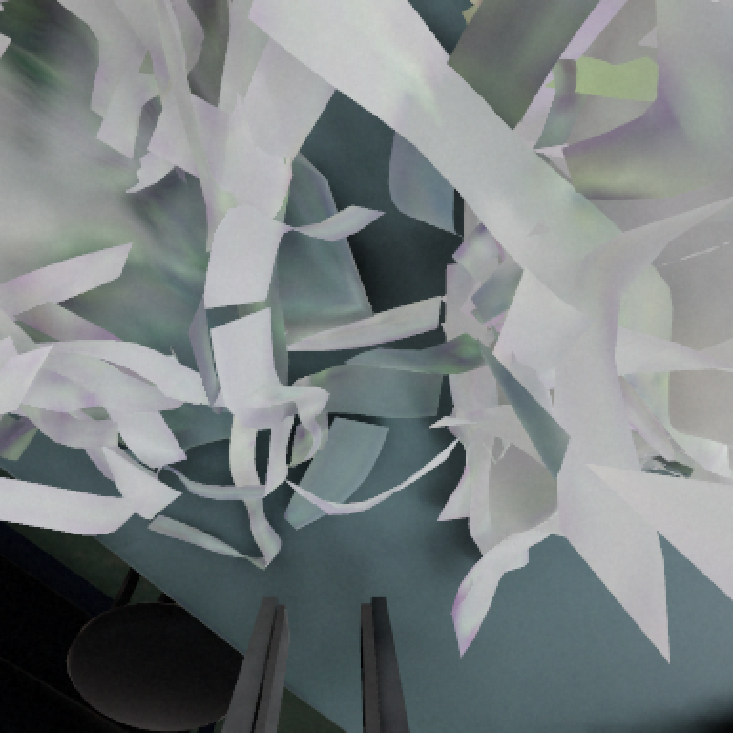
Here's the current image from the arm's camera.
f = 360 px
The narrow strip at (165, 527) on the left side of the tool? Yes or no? yes
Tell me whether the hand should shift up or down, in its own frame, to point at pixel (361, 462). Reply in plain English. For pointing at pixel (361, 462), the required vertical shift in the gripper frame is up.
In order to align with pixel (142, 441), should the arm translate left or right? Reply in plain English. To grasp pixel (142, 441), the jaws have to slide left.
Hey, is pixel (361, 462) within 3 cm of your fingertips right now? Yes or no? no
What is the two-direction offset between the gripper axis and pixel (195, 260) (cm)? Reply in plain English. Relative to where the gripper currently aims, pixel (195, 260) lies 3.3 cm to the left and 9.6 cm up.
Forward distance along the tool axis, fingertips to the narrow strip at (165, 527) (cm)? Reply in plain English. The approach-axis offset between the TCP and the narrow strip at (165, 527) is 4.1 cm.
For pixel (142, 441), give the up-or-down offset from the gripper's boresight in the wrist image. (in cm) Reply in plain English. Viewed through the wrist-mounted camera, pixel (142, 441) is displaced vertically from the gripper's boresight by 5.4 cm up.
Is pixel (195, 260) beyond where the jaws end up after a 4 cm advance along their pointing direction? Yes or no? no
